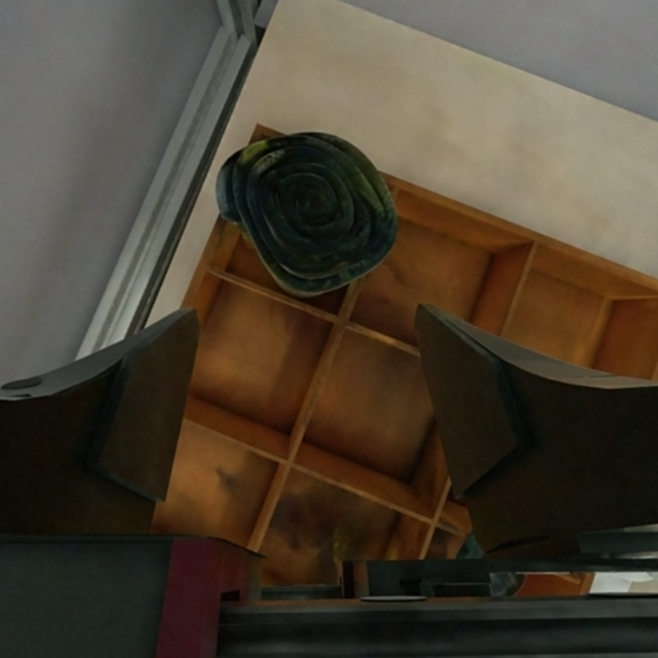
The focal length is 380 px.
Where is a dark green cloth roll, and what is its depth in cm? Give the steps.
Position in the image: (302, 214)
Opposite edges: (257, 142), (366, 273)
Size in pixels = √((366 - 257)² + (273 - 142)²) = 170 px
Real size ≈ 8.5 cm
Distance from the camera = focal length × real size / size in pixels = 380 × 8.5 / 170 = 19.0 cm
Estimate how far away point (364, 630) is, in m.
0.029
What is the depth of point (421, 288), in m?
0.258
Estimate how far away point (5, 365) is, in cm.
23.6
